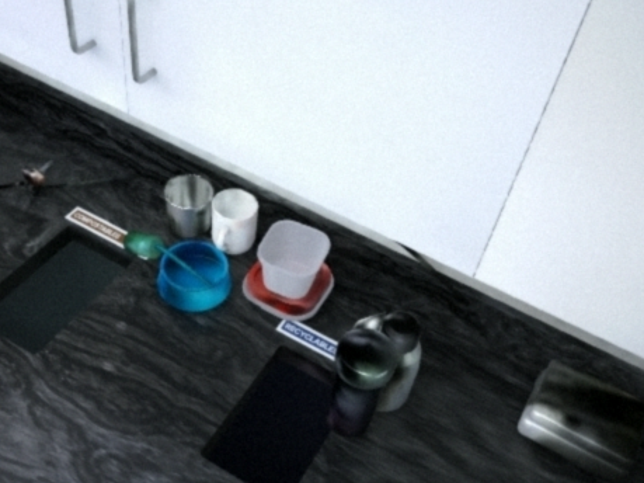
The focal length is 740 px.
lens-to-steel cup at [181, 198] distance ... 136.3 cm.
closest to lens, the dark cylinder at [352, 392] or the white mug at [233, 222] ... The dark cylinder.
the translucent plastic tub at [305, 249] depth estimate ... 123.4 cm.
